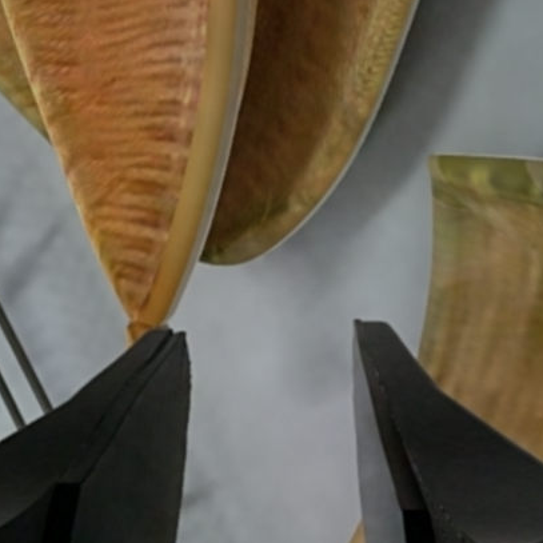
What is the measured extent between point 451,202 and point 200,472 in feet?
0.57

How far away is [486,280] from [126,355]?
0.09 meters

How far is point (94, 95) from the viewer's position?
24.4 centimetres

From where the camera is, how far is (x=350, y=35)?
0.20 metres

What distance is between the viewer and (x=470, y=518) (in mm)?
71

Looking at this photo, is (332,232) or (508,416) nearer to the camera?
(508,416)

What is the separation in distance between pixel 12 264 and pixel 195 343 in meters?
0.11

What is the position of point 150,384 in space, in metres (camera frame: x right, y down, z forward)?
(-0.015, 0.014, 0.119)

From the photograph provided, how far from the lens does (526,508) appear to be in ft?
0.24

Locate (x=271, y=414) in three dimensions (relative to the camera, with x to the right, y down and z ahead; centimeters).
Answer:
(0.0, 4.3, 28.6)

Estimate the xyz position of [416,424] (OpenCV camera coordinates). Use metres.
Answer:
(0.015, 0.016, 0.097)

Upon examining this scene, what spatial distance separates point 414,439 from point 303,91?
0.460 ft

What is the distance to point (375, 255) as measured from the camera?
0.24 metres

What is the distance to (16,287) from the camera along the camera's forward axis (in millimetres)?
383

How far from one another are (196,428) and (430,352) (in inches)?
5.24

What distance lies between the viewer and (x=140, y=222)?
0.754 feet

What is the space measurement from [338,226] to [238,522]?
0.390 feet

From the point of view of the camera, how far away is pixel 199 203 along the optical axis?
19.8 centimetres

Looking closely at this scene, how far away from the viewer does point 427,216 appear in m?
0.23
